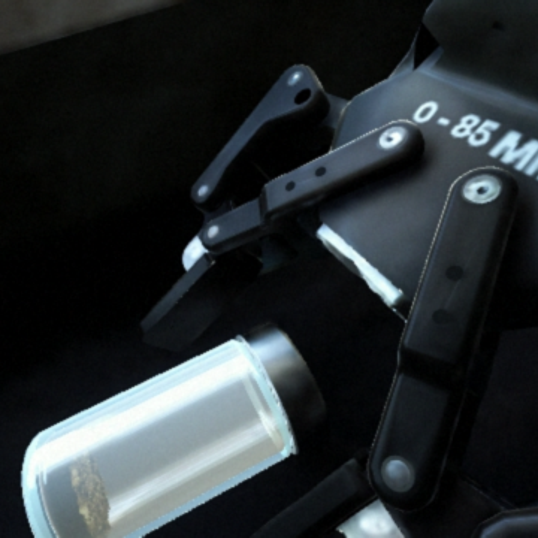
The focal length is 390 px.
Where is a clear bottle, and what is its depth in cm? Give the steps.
Pixel: (214, 428)
Opposite edges: (27, 514), (274, 396)
Apparent size = √((274 - 27)² + (514 - 396)²) = 274 px
Real size ≈ 7.6 cm
Depth = focal length · real size / apparent size = 390 · 7.6 / 274 = 10.8 cm
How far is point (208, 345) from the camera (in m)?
0.181
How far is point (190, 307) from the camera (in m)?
0.133
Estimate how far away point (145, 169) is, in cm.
25.7
